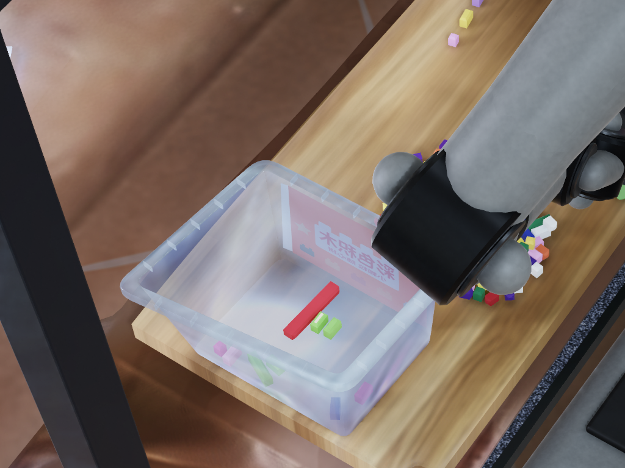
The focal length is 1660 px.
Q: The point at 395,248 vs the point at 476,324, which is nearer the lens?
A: point at 395,248
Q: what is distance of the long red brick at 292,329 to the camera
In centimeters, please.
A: 144
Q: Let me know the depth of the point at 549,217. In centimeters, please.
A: 148
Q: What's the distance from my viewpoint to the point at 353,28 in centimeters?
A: 231
